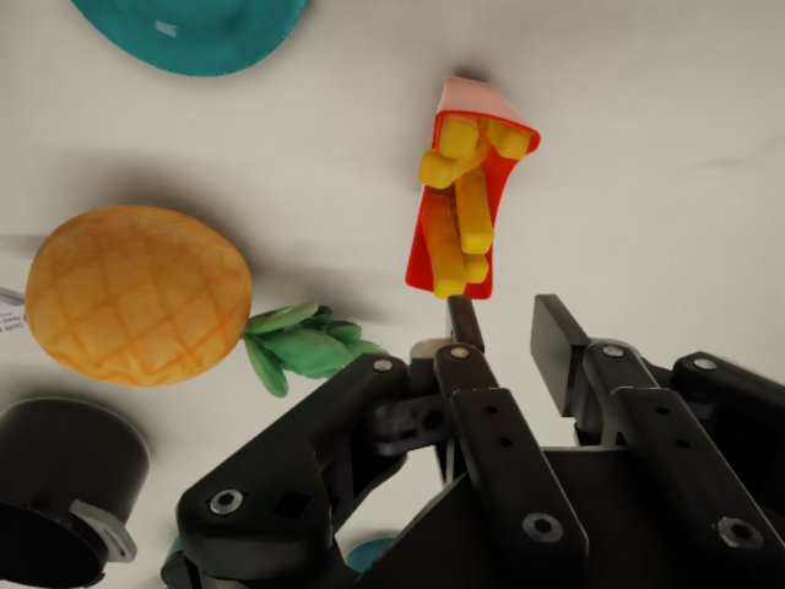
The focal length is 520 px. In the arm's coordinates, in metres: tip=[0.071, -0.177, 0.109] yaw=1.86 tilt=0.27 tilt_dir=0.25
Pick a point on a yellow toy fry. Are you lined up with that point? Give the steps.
Yellow toy fry: pixel (471, 242)
Spot straight below the gripper: (482, 248)
Error right in the image ≈ -0.004 m
Error up in the image ≈ 0.003 m
Image right, in the arm's axes = (cos(yaw), sin(yaw)) = (cos(1.86), sin(1.86)) = (-0.285, 0.958)
Image up, in the arm's axes = (-sin(yaw), cos(yaw)) = (-0.958, -0.285)
Move = error right × image right + error up × image up = -0.004 × (-0.285, 0.958) + 0.003 × (-0.958, -0.285) = (-0.002, -0.005) m
Goal = tip + move = (0.071, -0.177) + (-0.002, -0.005) = (0.069, -0.182) m
Length of the move = √((-0.002)² + (-0.005)²) = 0.005 m
Lined up (within 0.02 m)? 0.005 < 0.02, so yes
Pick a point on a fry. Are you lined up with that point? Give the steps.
Fry: pixel (453, 142)
Spot straight below the gripper: (482, 248)
Error right in the image ≈ -0.014 m
Error up in the image ≈ 0.047 m
Image right, in the arm's axes = (cos(yaw), sin(yaw)) = (cos(1.86), sin(1.86)) = (-0.285, 0.958)
Image up, in the arm's axes = (-sin(yaw), cos(yaw)) = (-0.958, -0.285)
Move = error right × image right + error up × image up = -0.014 × (-0.285, 0.958) + 0.047 × (-0.958, -0.285) = (-0.041, -0.027) m
Goal = tip + move = (0.071, -0.177) + (-0.041, -0.027) = (0.030, -0.204) m
Length of the move = √((-0.041)² + (-0.027)²) = 0.049 m
Lined up (within 0.02 m)? 0.049 ≥ 0.02, so no
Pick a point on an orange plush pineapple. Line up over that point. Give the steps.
Orange plush pineapple: pixel (166, 301)
Spot straight below the gripper: (482, 248)
Error right in the image ≈ -0.132 m
Error up in the image ≈ -0.026 m
Image right, in the arm's axes = (cos(yaw), sin(yaw)) = (cos(1.86), sin(1.86)) = (-0.285, 0.958)
Image up, in the arm's axes = (-sin(yaw), cos(yaw)) = (-0.958, -0.285)
Move = error right × image right + error up × image up = -0.132 × (-0.285, 0.958) + (-0.026) × (-0.958, -0.285) = (0.063, -0.119) m
Goal = tip + move = (0.071, -0.177) + (0.063, -0.119) = (0.134, -0.296) m
Length of the move = √(0.063² + (-0.119)²) = 0.135 m
Lined up to begin with (within 0.02 m)? 0.135 ≥ 0.02, so no
